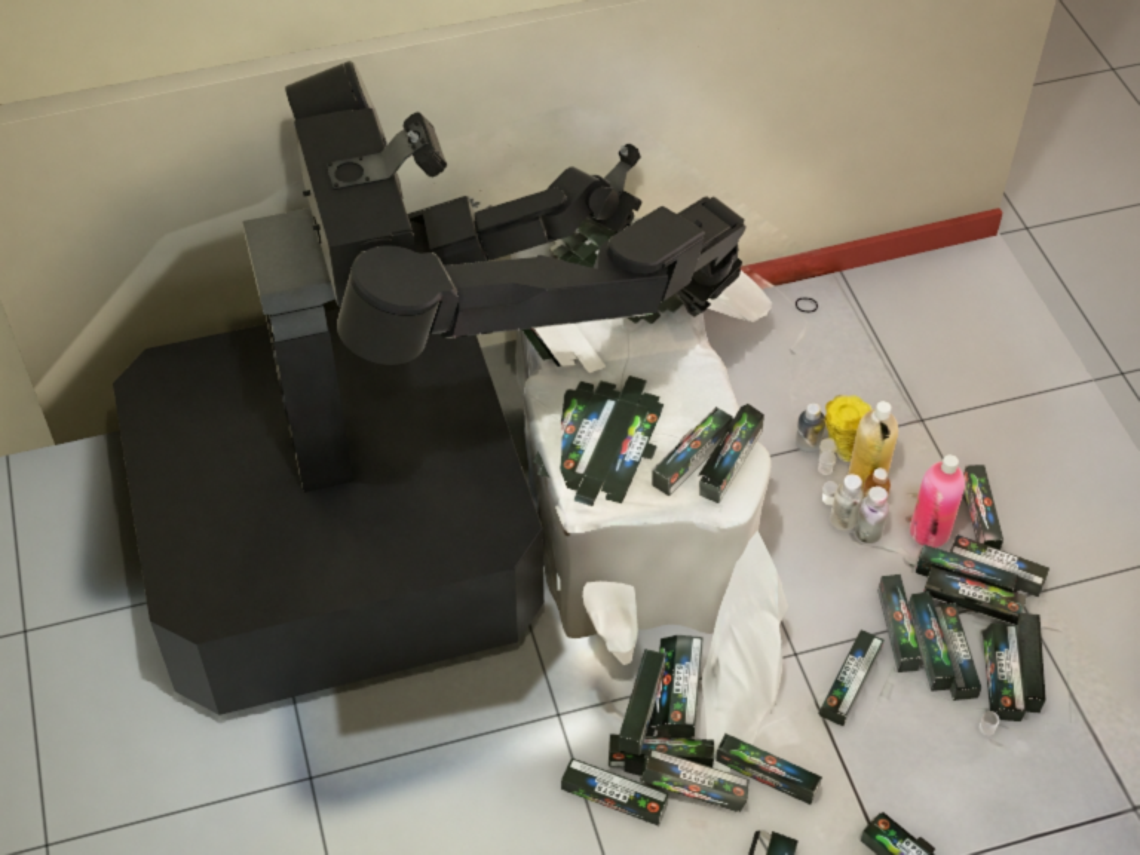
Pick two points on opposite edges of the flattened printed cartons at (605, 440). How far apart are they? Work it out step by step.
Physical span ≈ 13.7 cm
Opposite edges: (561, 439), (648, 441)
Span in the image = √((648 - 561)² + (441 - 439)²) = 87 px
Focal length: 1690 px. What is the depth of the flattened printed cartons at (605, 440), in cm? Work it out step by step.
Distance from the camera = focal length · physical span / span in the image = 1690 · 13.7 / 87 = 266.1 cm
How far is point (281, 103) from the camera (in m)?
2.598
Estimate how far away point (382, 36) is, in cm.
260.1
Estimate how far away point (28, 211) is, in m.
2.608
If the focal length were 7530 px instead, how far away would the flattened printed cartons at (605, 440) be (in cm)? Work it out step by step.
Distance from the camera = focal length · physical span / span in the image = 7530 · 13.7 / 87 = 1185.8 cm
